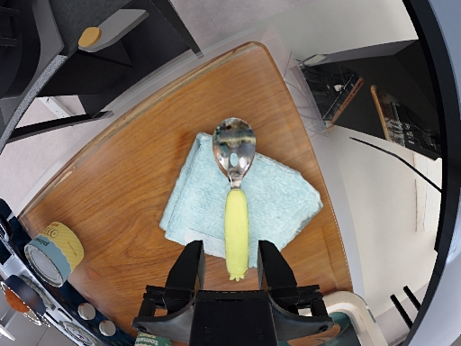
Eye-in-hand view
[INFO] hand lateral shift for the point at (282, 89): right: 1.6 inches
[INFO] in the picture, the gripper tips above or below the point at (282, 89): below
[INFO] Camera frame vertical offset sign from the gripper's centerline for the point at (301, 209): up
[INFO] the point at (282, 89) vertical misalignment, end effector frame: up: 4.4 inches
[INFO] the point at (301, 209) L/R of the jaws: right
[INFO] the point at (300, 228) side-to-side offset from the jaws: right: 2.5 inches
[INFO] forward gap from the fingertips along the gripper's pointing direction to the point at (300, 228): 1.5 inches
